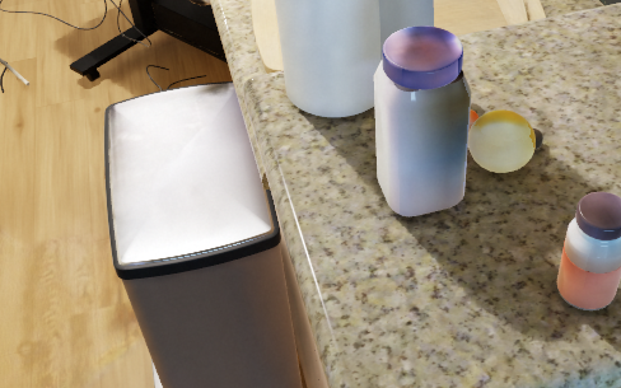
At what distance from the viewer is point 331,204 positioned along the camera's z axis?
0.826 m

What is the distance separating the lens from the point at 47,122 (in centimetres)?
251.3

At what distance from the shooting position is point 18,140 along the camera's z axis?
8.080 ft

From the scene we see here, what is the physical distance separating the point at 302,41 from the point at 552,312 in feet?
1.234

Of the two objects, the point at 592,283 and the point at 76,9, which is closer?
the point at 592,283

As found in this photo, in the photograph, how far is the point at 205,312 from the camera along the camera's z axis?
4.324 ft

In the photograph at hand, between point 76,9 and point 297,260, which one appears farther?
point 76,9

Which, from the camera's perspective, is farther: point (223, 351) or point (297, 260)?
point (223, 351)

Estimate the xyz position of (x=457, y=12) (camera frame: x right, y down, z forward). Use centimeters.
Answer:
(22.0, -27.2, 120.0)

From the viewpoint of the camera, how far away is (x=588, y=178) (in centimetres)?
82.3

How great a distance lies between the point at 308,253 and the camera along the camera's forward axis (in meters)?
0.782

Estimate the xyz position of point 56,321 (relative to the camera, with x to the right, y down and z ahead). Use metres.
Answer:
(-0.608, 0.305, 1.970)

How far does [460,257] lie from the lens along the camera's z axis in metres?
0.764

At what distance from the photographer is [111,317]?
1.964 metres

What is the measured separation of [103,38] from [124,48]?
214mm

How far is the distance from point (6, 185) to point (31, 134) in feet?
0.720

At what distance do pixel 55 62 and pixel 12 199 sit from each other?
2.113 feet
